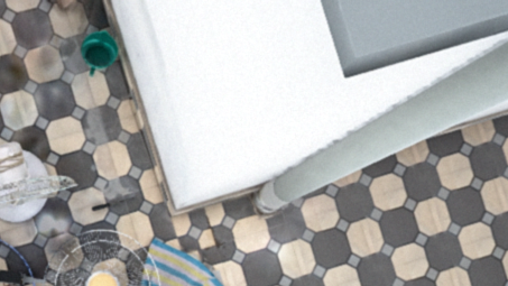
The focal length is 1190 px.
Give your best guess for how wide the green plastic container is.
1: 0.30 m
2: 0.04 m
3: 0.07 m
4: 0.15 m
4
